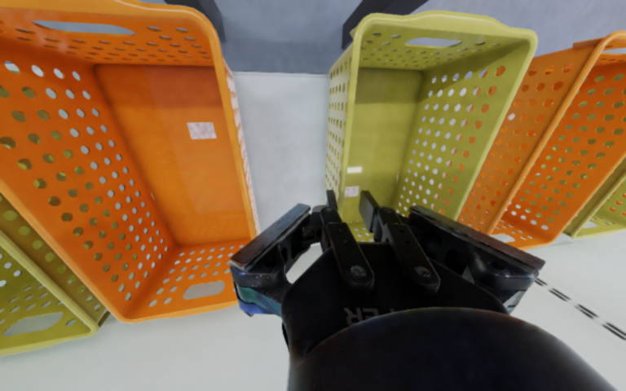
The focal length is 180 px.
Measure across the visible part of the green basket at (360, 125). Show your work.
Real size ≈ 19.3 cm
Opposite edges: (328, 81), (486, 155)
Size in pixels = √((486 - 328)² + (155 - 81)²) = 174 px
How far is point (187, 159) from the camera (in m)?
0.245
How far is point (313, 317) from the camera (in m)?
0.060
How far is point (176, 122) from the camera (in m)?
0.223
